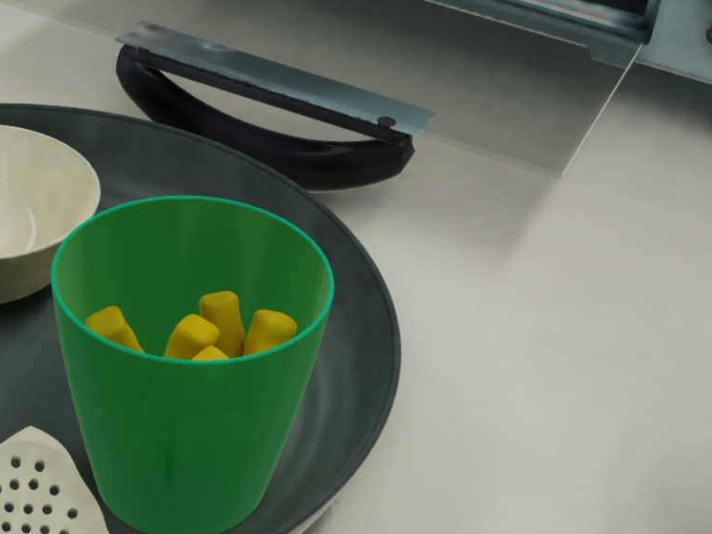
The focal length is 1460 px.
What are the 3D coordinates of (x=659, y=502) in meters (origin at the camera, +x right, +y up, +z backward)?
(0.099, -0.076, -0.475)

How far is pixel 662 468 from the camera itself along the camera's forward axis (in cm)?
48.8

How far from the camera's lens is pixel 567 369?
0.524 metres

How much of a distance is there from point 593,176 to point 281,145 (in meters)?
0.144

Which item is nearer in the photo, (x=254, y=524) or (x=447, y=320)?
(x=254, y=524)

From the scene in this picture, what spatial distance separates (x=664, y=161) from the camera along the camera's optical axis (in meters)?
0.652

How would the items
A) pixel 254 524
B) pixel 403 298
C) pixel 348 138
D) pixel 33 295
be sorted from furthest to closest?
pixel 348 138 → pixel 403 298 → pixel 33 295 → pixel 254 524

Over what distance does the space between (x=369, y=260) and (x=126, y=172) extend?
115mm

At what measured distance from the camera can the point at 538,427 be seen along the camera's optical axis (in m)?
0.497

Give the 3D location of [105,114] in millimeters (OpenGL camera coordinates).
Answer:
(-96, 58, -555)

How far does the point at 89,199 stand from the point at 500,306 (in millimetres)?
158

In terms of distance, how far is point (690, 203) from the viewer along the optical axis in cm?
62.6

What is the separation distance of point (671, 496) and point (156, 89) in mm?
259

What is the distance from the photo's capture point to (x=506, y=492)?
0.469 m

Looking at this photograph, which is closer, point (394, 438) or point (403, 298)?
point (394, 438)

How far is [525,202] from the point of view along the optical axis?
61.0 cm

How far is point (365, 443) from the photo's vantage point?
16.76 inches

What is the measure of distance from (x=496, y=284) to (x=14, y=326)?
18.3 centimetres

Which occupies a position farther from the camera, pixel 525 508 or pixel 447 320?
pixel 447 320

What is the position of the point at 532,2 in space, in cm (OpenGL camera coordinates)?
(8.1, 12.2, -67.5)

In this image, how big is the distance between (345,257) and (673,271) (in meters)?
0.149

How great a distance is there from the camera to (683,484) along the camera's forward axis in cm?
48.3

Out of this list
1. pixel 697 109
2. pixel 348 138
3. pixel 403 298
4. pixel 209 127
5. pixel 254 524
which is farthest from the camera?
pixel 697 109
